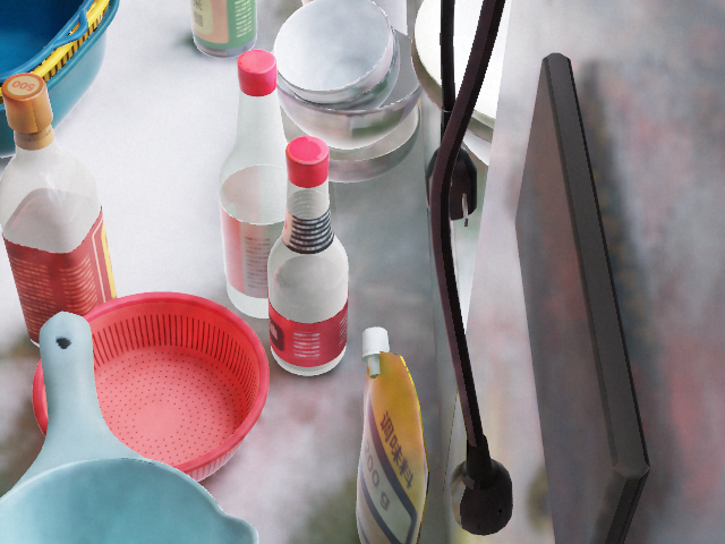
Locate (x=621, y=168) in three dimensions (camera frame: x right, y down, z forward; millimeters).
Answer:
(75, -30, 353)

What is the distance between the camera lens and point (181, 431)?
36.70 inches

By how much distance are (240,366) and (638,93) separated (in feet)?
2.144

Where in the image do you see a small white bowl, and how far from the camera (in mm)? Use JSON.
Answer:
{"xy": [331, 39], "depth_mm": 1079}

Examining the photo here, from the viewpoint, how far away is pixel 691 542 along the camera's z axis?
0.279 metres

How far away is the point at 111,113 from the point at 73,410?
45.1cm

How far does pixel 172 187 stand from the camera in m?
1.120

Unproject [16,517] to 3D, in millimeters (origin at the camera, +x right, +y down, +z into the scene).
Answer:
(-225, 160, 789)

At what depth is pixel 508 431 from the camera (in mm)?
573

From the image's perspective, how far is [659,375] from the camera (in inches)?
12.12

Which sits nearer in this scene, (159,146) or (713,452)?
(713,452)

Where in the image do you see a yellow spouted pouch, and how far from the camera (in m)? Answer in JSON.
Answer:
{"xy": [387, 510], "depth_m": 0.791}

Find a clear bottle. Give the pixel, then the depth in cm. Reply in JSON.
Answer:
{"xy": [318, 345], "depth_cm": 94.2}

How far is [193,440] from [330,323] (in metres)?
0.137

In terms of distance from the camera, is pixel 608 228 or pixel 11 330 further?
pixel 11 330

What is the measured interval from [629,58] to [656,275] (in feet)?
0.230

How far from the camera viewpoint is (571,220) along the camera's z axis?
1.217 ft

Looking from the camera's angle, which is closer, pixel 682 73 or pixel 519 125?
pixel 682 73

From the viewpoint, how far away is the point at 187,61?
4.095ft

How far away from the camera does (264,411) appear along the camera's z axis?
95.0cm
